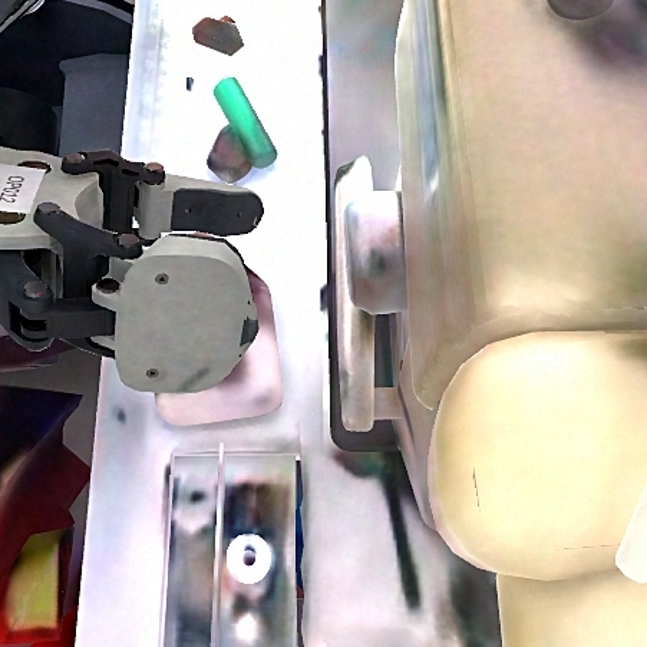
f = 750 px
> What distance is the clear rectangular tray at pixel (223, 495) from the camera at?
around 362 mm
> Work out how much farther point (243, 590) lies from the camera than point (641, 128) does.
around 184 mm
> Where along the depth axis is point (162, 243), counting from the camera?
around 236 mm
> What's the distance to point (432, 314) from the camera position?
around 202 mm
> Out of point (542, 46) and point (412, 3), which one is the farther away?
point (412, 3)
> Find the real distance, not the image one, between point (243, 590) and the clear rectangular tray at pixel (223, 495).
around 43 mm
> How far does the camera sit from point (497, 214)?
around 171 mm
